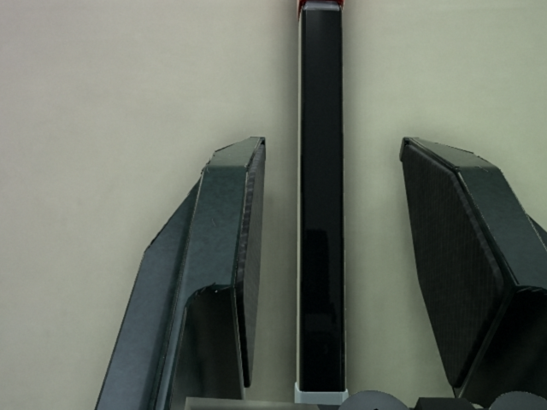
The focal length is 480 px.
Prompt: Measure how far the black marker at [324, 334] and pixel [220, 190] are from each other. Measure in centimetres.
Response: About 4.3 cm

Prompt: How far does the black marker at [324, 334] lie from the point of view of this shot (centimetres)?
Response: About 9.9 cm

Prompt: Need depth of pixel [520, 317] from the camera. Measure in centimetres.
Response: About 6.1 cm

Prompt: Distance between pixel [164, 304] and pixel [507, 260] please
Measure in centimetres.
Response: About 4.5 cm

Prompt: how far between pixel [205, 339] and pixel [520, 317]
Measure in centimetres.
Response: About 4.1 cm

